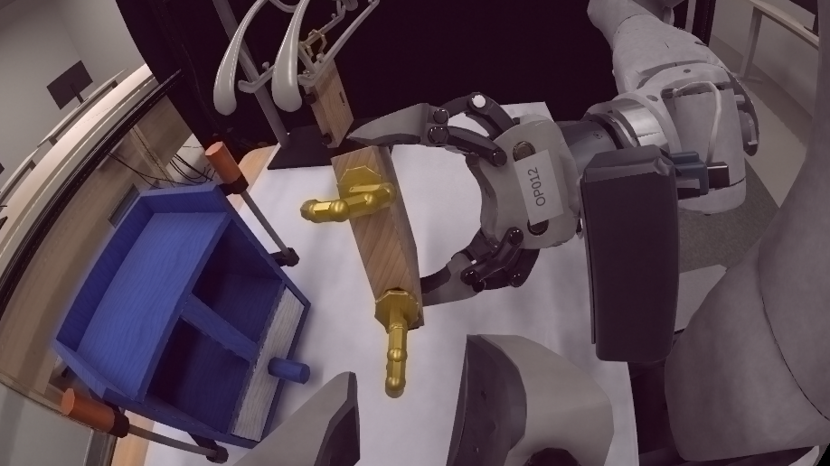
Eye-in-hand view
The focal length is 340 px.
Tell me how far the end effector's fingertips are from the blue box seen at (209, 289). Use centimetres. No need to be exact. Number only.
31

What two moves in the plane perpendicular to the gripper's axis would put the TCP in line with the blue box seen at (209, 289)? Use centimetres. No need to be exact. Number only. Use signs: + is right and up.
-21, -7

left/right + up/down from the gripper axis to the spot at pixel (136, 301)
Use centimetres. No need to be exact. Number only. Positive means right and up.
-20, -3

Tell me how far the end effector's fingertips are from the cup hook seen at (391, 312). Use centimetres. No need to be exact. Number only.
5

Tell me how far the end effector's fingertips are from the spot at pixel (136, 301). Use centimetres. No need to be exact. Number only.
22

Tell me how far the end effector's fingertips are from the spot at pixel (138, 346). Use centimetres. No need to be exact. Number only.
19

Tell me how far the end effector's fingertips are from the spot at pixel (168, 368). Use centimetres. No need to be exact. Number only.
30

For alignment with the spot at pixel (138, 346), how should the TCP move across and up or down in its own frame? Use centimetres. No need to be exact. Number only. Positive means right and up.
-17, -5

